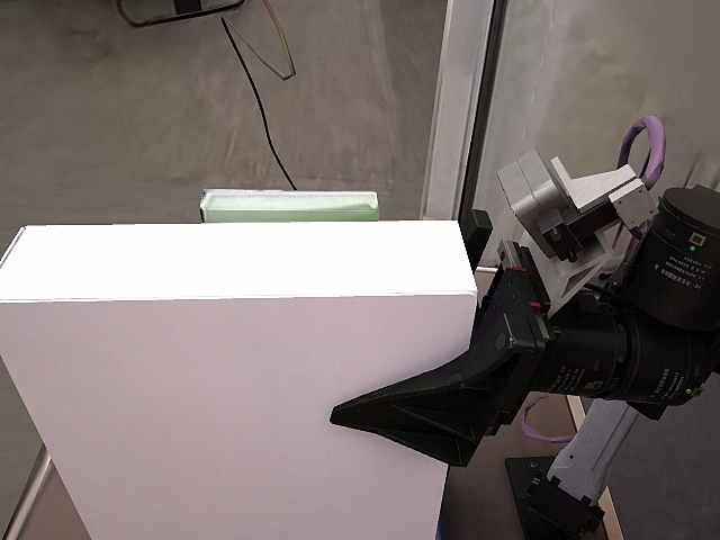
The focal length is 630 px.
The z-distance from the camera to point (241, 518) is forty-two centimetres.
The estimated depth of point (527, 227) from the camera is thirty-one centimetres.
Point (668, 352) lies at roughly thirty-six centimetres from the camera.
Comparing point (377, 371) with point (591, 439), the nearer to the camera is point (377, 371).
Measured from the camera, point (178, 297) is thirty centimetres away.
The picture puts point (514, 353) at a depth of thirty centimetres.
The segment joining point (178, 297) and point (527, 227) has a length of seventeen centimetres.
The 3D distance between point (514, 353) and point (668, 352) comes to eleven centimetres.
